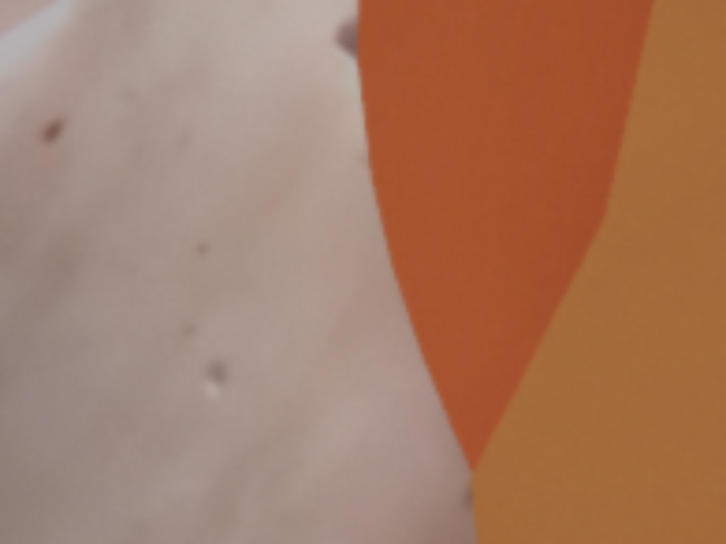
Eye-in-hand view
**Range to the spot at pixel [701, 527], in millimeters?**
112

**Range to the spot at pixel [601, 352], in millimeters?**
119

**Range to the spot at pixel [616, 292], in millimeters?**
119

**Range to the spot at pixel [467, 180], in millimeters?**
176

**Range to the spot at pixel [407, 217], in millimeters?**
181

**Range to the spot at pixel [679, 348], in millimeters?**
114

